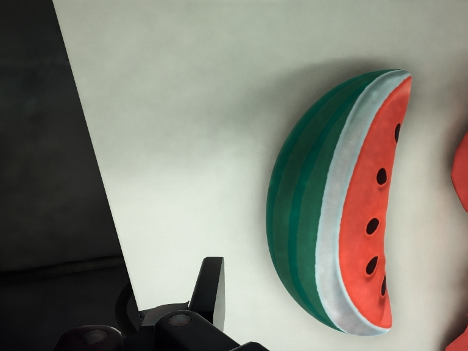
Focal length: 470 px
the watermelon slice toy camera depth (centimetres):
18.8
the watermelon slice toy measured width (centimetres):
5.3
